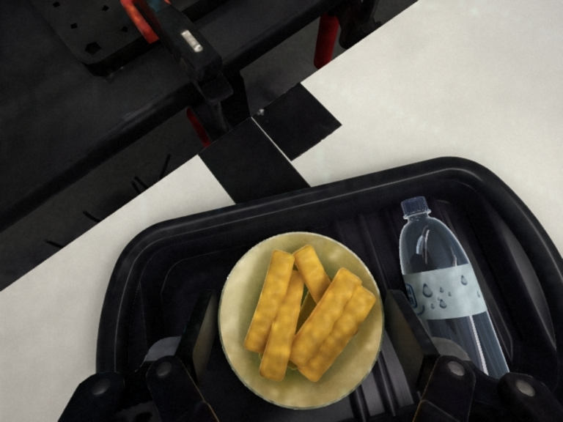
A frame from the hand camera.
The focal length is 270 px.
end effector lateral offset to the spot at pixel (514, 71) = 0.181m right
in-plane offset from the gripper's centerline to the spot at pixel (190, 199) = 0.074m left and 0.028m up
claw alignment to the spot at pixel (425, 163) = 0.079m right and 0.058m up
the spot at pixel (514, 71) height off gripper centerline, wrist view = 0.113m up
